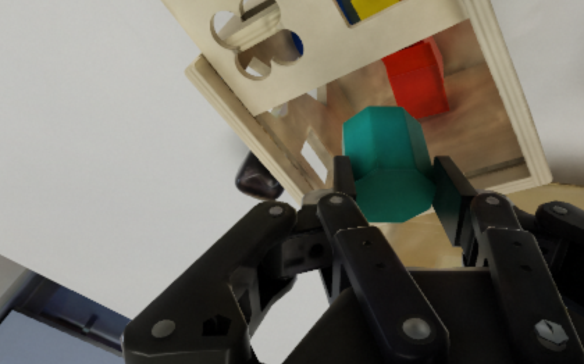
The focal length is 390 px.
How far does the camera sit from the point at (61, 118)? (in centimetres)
Close to 46 centimetres.
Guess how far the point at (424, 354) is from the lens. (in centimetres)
Around 7 centimetres.
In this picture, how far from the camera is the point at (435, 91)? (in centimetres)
About 24 centimetres.
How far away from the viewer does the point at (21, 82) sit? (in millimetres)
Estimated at 432 millimetres.
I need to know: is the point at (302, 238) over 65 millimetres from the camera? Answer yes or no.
yes
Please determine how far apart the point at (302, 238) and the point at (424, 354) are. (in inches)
Around 2 inches.
